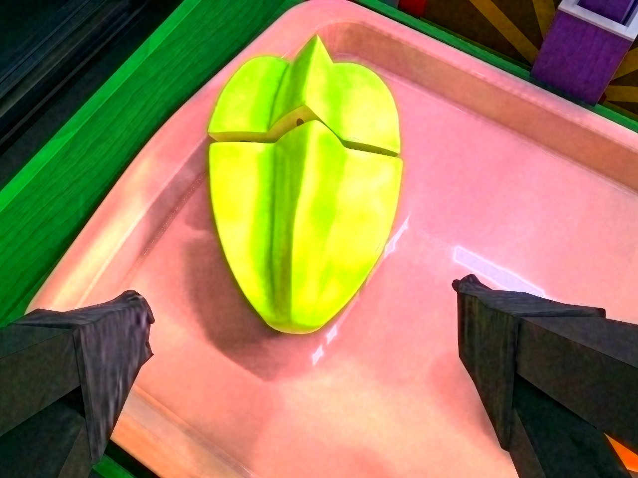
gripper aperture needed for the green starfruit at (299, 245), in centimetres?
4.4

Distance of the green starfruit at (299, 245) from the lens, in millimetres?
155

